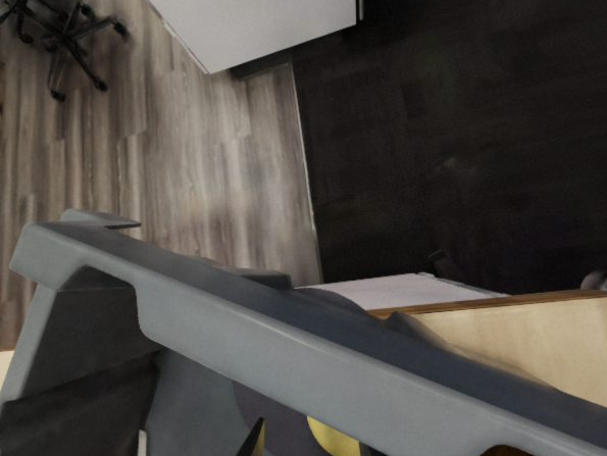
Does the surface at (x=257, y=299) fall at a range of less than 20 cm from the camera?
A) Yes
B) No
A) Yes
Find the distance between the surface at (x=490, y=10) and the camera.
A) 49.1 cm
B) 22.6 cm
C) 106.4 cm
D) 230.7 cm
C) 106.4 cm
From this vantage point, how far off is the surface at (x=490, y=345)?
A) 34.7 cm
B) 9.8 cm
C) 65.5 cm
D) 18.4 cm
D) 18.4 cm
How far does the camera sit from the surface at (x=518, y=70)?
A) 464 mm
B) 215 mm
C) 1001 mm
C) 1001 mm
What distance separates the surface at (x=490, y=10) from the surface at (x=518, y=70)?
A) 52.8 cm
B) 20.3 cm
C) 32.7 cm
C) 32.7 cm
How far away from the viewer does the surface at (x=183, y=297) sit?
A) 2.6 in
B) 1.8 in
A) 2.6 in
